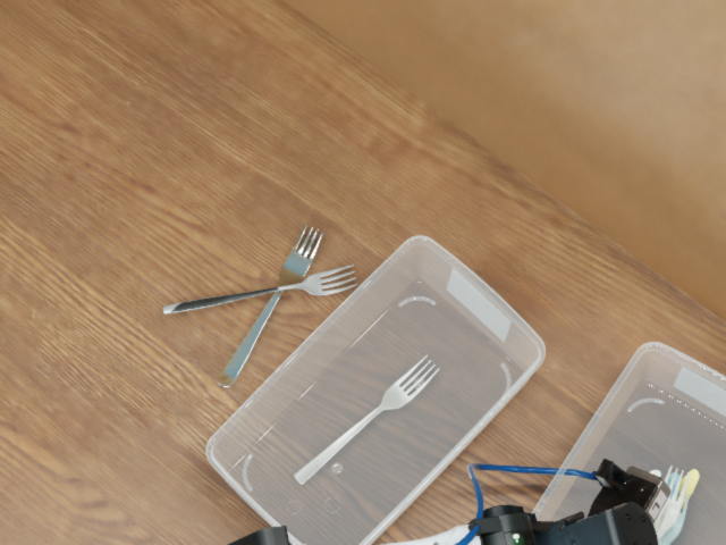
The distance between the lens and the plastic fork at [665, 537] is 2.34 m.
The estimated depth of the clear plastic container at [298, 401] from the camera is 2.41 m.
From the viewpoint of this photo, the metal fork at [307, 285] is 2.44 m away.
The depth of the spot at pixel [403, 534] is 2.36 m.
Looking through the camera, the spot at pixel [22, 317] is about 2.44 m away.
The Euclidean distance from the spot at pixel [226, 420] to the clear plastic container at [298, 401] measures 0.08 m.
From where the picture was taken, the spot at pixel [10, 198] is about 2.48 m away.
